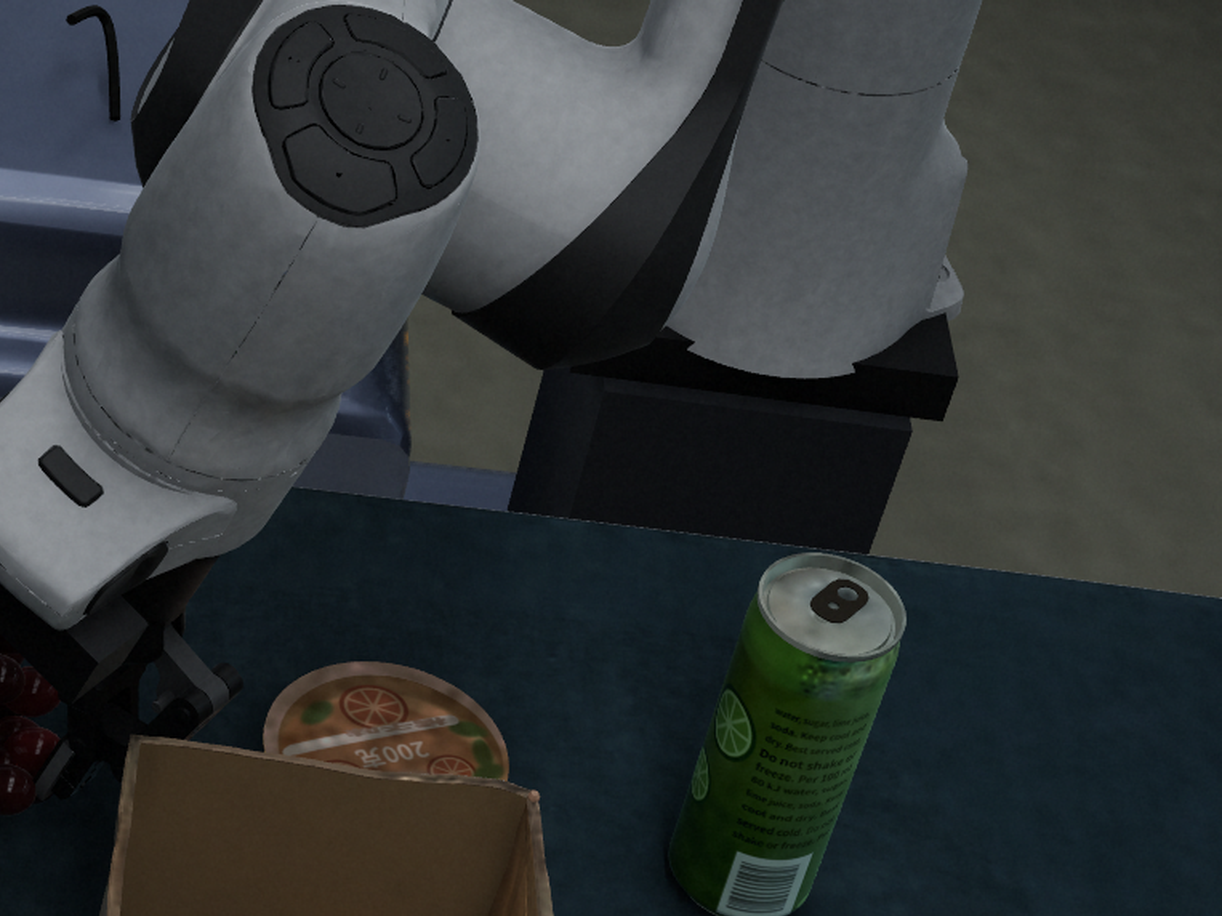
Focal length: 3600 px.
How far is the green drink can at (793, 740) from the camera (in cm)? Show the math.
True size: about 5.5 cm
Edges: (712, 714), (858, 762)
Size in the image = sqrt((858 - 712)^2 + (762 - 714)^2) = 154 px
Depth = focal length * true size / size in the image = 3600 * 5.5 / 154 = 128.6 cm
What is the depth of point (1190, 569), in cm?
277.1
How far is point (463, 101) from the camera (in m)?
1.04
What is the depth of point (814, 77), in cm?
149.3
